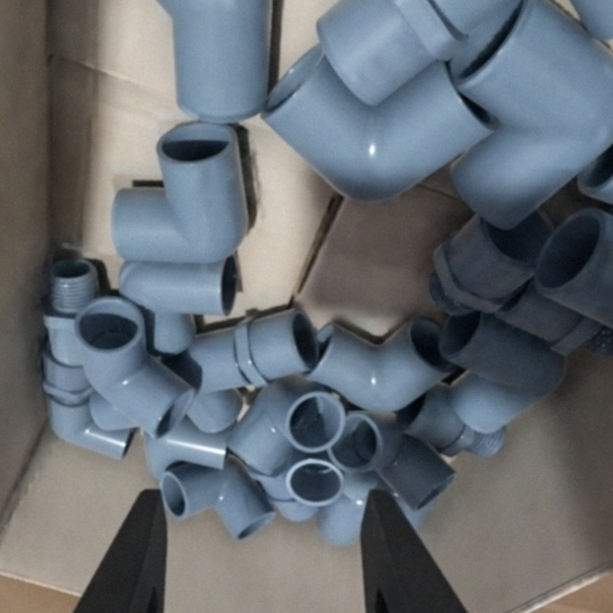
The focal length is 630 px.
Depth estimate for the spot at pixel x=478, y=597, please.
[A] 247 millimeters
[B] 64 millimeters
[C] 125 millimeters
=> [A] 247 millimeters
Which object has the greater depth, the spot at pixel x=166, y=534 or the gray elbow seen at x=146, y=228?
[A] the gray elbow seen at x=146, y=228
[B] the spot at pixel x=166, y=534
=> [A] the gray elbow seen at x=146, y=228
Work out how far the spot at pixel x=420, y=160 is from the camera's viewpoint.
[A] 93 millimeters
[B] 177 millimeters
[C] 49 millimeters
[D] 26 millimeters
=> [B] 177 millimeters
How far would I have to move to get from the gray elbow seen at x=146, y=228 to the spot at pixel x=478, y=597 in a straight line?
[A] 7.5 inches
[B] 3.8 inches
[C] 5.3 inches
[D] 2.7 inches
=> [A] 7.5 inches
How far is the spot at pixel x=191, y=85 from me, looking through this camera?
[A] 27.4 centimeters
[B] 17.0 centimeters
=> [B] 17.0 centimeters
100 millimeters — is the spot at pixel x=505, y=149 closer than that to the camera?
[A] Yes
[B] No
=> [B] No
